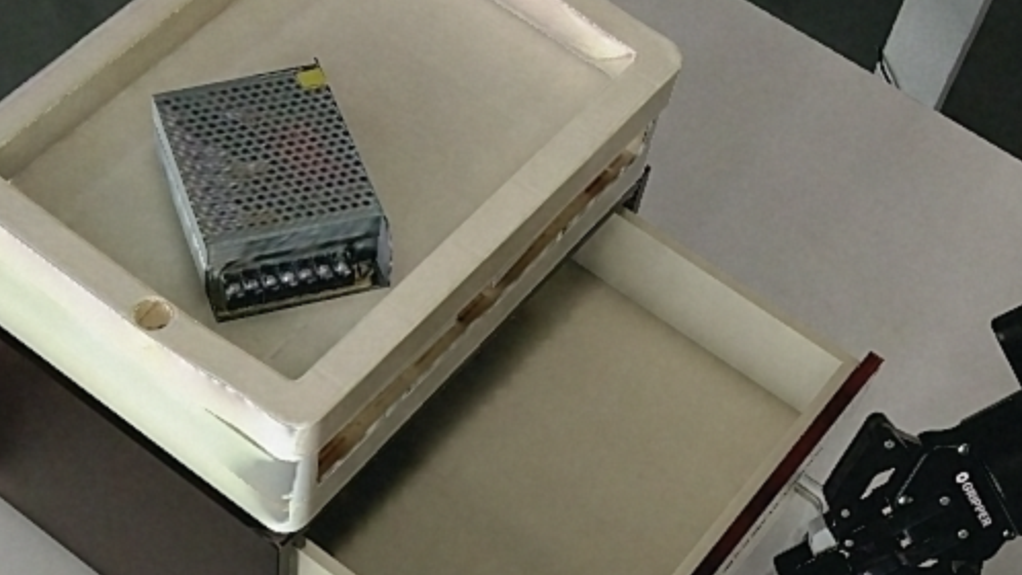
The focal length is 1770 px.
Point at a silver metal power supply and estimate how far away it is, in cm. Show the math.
Pixel: (319, 226)
Opposite edges: (247, 76), (298, 305)
Size in the image = √((298 − 247)² + (305 − 76)²) = 235 px
True size ≈ 12.9 cm
Depth = focal length × true size ÷ size in the image = 1770 × 12.9 ÷ 235 = 97.2 cm
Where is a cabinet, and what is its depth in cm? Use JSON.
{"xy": [672, 376], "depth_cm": 111.9}
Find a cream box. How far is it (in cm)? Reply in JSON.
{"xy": [413, 48], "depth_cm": 101.8}
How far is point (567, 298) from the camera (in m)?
1.14
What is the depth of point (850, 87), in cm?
144.9
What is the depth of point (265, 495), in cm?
90.2
